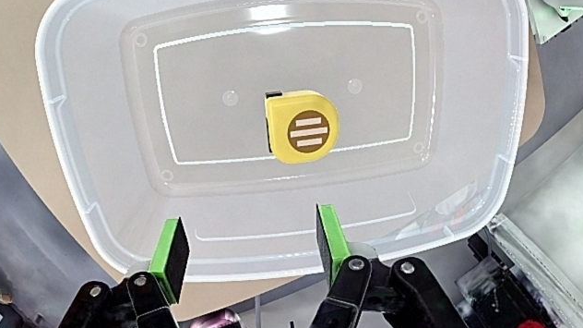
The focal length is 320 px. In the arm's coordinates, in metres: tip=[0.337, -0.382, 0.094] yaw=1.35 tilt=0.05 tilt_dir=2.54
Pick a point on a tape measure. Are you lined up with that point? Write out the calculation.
Tape measure: at (288, 129)
Where the gripper would land: (248, 133)
Error right in the image ≈ 0.032 m
Error up in the image ≈ 0.011 m
Image right, in the arm's axes = (cos(yaw), sin(yaw)) = (cos(1.35), sin(1.35)) = (0.219, 0.976)
Image up, in the arm's axes = (-sin(yaw), cos(yaw)) = (-0.976, 0.219)
Move = error right · image right + error up · image up = 0.032 · (0.219, 0.976) + 0.011 · (-0.976, 0.219) = (-0.004, 0.034) m
Goal = tip + move = (0.337, -0.382) + (-0.004, 0.034) = (0.333, -0.348) m
Distance to move = √((-0.004)² + 0.034²) = 0.034 m
Lined up (within 0.02 m)? 0.034 ≥ 0.02, so no
